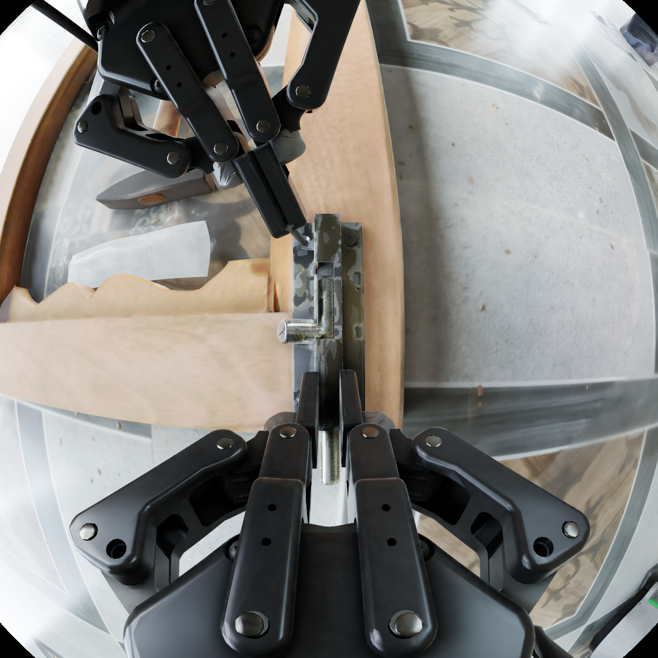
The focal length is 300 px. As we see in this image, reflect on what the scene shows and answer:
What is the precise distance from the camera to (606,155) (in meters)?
0.179

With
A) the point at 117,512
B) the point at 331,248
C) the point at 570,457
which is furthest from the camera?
the point at 570,457

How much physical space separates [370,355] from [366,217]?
6.8 centimetres

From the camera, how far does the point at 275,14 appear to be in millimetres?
68

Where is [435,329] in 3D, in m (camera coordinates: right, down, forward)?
(0.062, 0.000, 0.172)

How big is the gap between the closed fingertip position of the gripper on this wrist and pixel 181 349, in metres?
0.077

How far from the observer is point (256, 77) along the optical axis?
0.256 ft

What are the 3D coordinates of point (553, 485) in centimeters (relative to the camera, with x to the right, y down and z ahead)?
(17.2, 12.0, 16.6)

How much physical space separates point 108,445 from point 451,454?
22.0 centimetres

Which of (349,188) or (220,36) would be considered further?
(349,188)

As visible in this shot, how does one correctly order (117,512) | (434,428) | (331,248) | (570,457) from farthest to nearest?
(570,457), (331,248), (434,428), (117,512)

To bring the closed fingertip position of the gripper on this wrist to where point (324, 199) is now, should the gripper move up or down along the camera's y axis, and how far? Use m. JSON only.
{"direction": "up", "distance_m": 0.092}

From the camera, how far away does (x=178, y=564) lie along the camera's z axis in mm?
61

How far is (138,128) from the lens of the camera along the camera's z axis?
9.5 centimetres

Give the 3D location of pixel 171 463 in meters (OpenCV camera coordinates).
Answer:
(-0.044, 0.037, 0.071)

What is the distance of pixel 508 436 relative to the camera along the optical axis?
0.168 metres

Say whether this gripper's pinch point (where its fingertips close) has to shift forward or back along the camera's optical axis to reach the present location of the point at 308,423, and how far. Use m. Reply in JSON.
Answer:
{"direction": "back", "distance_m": 0.038}

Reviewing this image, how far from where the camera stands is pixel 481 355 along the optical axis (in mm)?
171

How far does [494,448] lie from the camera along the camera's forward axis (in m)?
0.168

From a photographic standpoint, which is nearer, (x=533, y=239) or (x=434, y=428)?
(x=434, y=428)

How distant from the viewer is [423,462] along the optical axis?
77mm

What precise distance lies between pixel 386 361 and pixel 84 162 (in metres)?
0.298

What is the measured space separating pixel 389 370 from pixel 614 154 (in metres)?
0.341

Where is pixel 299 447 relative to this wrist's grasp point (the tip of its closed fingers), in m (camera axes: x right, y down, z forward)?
(-0.008, 0.006, -0.052)

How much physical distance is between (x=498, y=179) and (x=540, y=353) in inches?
4.95

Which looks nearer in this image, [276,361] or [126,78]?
[126,78]

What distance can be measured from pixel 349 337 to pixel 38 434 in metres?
0.282
